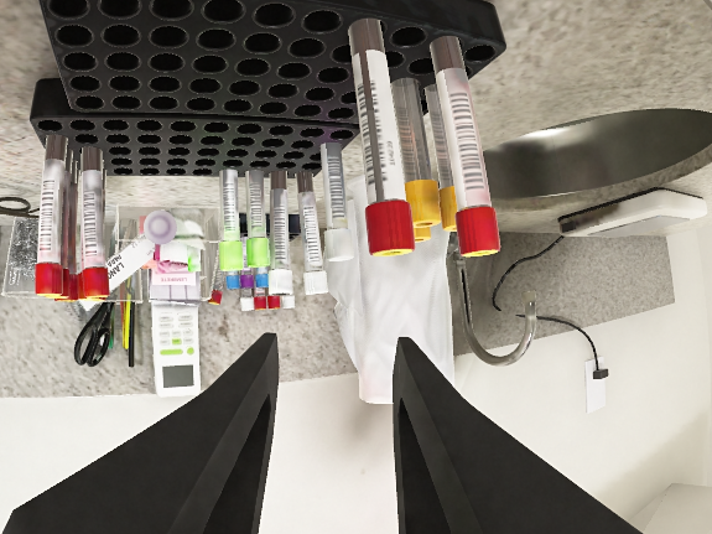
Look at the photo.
Distance of the black tube rack at 279,46 from the lens? Give it in inches. Round it. Reply in plain English.
Answer:
I'd say 6 inches.
What's the as-the-crow-flies distance from the surface at 648,138 to the red capped blood tube at 91,205? Give it in inches. Round it. Reply in plain English.
Answer:
About 26 inches apart.
Let me know whether the surface at 577,283 is farther from the camera than 10 inches.
Answer:
Yes.
